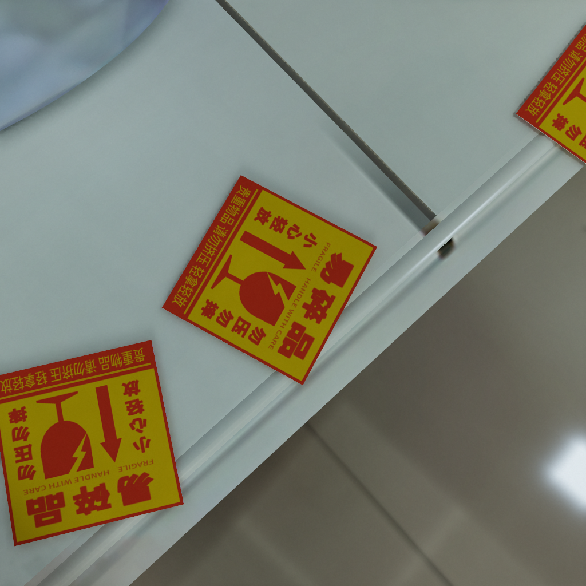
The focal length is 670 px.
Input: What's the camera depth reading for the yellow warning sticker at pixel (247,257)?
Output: The depth is 20.6 cm.
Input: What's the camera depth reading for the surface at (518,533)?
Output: The depth is 90.0 cm.
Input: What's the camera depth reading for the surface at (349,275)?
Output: The depth is 20.6 cm.
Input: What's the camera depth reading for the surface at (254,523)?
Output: The depth is 89.7 cm.
